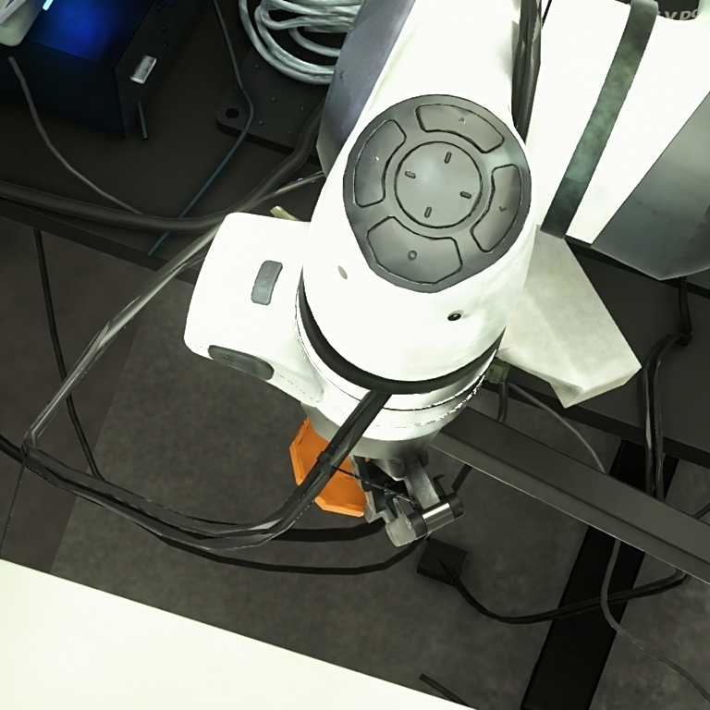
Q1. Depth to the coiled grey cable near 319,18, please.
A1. About 5.1 feet from the camera.

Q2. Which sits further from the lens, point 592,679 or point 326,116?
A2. Point 592,679 is farther.

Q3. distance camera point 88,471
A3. I'd estimate 7.3 feet.

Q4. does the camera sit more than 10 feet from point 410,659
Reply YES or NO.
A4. NO

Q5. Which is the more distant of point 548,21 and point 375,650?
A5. Point 375,650.

